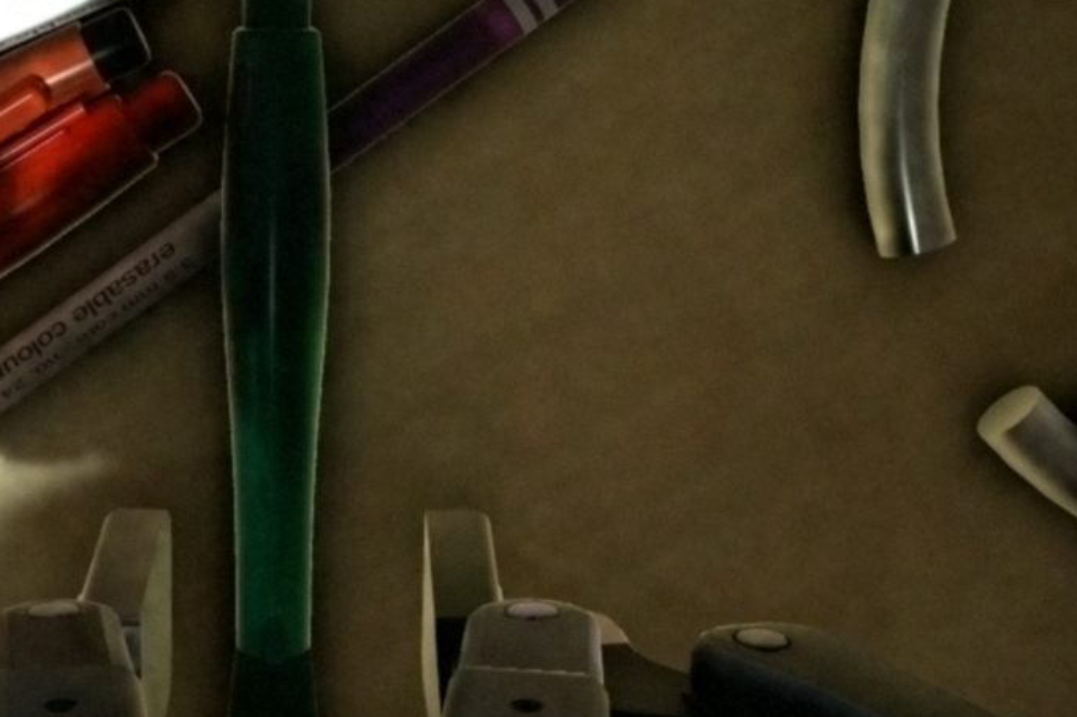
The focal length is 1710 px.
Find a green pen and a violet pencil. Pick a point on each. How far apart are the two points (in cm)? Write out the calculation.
Green pen: pixel (293, 110), depth: about 20.2 cm
Violet pencil: pixel (160, 268), depth: about 21.6 cm
Difference in the image plane: about 2.5 cm
Depth difference = 21.6 - 20.2 = 1.4 cm
Total distance = sqrt(difference in the image plane^2 + depth difference^2) = sqrt(2.5^2 + 1.4^2) = 2.9 cm
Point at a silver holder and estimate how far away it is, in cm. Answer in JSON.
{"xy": [897, 2], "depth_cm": 21.0}
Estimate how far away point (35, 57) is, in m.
0.211
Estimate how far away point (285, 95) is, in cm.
20.1
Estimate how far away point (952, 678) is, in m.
0.233
